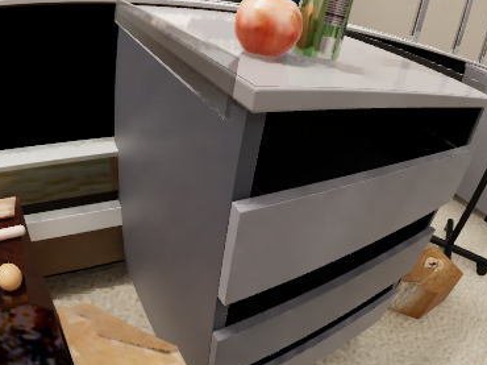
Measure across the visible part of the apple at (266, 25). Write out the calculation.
True span ≈ 7.4 cm
Endpoints: (235, 19), (301, 33)
Span in the image = √((301 − 235)² + (33 − 19)²) = 67 px
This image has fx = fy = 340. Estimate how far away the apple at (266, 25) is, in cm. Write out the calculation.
Distance from the camera = focal length × true span ÷ span in the image = 340 × 7.4 ÷ 67 = 37.6 cm
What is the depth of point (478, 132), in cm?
184.9
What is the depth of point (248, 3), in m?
0.341
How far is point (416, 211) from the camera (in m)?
0.606
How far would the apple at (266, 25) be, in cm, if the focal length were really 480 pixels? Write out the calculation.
Distance from the camera = focal length × true span ÷ span in the image = 480 × 7.4 ÷ 67 = 53.0 cm
